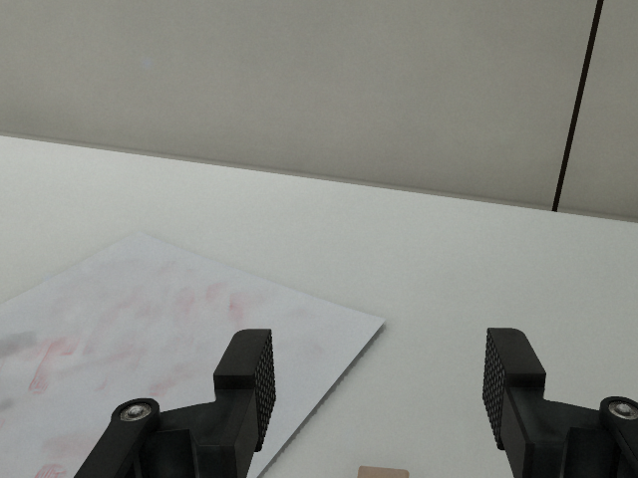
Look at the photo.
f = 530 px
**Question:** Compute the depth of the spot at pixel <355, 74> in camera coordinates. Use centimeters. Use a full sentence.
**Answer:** From where the picture was taken, the spot at pixel <355, 74> is about 45.9 cm away.

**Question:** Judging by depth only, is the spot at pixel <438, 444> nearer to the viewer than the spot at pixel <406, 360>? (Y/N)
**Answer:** Y.

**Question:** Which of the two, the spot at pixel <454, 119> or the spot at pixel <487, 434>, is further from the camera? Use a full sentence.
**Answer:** In this photo, of the spot at pixel <454, 119> and the spot at pixel <487, 434>, the more distant one is the spot at pixel <454, 119>.

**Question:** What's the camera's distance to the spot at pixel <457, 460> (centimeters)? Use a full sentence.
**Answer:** The distance between the camera and the spot at pixel <457, 460> comes out to 23.3 cm.

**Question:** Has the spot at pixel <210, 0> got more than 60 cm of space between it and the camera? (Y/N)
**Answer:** N.

